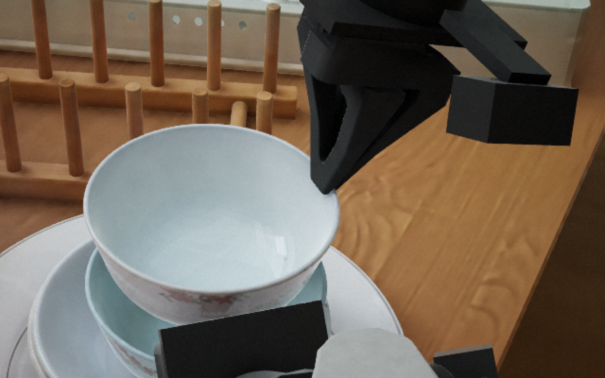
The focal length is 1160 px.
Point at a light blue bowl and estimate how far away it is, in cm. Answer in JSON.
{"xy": [171, 223], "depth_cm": 57.3}
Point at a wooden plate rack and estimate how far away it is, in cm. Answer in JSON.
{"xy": [206, 102], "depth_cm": 68.5}
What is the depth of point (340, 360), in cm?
30.7
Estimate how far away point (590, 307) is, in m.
1.863
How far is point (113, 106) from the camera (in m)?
0.806
